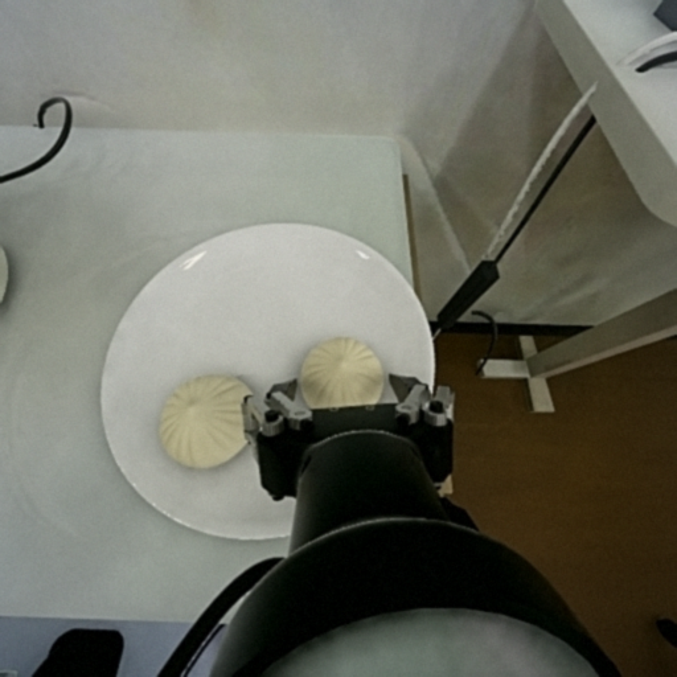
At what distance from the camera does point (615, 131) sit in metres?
0.182

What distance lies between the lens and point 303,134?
42.3 centimetres

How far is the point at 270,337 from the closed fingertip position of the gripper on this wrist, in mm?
91

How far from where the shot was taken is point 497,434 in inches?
37.72

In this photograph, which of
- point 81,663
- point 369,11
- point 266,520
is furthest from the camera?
point 81,663

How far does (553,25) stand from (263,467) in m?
0.457

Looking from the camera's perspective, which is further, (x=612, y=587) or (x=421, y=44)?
(x=612, y=587)

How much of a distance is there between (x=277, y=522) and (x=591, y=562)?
1194 mm

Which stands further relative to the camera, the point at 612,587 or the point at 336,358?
the point at 612,587

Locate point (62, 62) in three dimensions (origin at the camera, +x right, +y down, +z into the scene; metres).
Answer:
(-0.390, -0.390, 0.362)

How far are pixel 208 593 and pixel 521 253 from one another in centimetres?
86.8

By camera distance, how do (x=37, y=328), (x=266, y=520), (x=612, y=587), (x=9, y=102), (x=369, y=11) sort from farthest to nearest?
1. (x=612, y=587)
2. (x=9, y=102)
3. (x=369, y=11)
4. (x=37, y=328)
5. (x=266, y=520)

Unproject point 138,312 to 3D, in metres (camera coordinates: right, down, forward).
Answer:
(-0.206, -0.027, 0.263)

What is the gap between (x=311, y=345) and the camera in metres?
0.268

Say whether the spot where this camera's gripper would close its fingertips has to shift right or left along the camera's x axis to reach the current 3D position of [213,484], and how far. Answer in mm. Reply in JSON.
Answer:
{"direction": "left", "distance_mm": 107}

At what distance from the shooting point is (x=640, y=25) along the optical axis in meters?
0.219

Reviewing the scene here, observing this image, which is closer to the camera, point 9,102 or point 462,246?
point 9,102

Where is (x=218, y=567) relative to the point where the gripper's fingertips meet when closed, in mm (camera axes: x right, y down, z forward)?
(-98, 144, -36)

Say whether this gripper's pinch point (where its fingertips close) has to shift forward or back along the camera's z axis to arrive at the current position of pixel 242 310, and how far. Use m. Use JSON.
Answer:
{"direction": "forward", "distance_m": 0.048}

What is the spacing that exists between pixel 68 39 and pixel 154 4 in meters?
0.139

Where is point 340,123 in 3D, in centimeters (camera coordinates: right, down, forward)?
(0.3, -35.3, 42.0)

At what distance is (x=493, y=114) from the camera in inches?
15.85

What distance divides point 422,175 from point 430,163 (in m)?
0.024

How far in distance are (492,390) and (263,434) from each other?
3.700ft

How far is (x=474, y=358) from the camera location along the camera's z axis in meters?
1.075

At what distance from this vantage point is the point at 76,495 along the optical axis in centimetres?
21.9

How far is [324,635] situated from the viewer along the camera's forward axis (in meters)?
0.033
